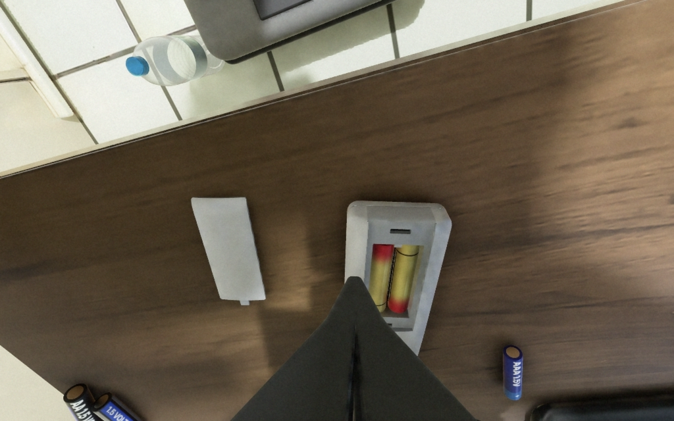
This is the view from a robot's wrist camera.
The z-distance from the camera to the blue battery at 513,364 is 7.0 inches.
A string stretched from point 573,306 to the gold battery at 397,298 would measure 4.1 inches.
The clear water bottle at 168,63 is more remote from the camera than the gold battery at 397,298 by 15.7 inches.
